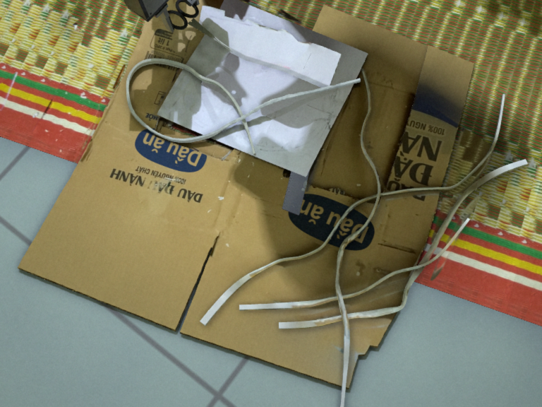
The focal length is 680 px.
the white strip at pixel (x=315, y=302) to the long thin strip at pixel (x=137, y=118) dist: 42 centimetres
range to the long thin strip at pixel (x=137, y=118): 111 centimetres
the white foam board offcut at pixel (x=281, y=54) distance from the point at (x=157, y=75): 21 centimetres
